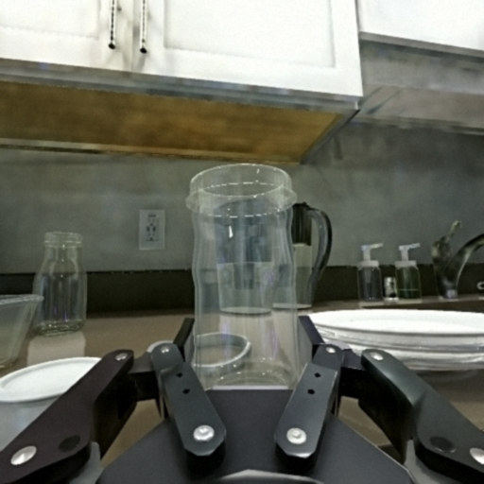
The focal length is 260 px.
Tell me the gap between the fingertips and the clear glass bottle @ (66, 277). Report lengths in centimeters. 38
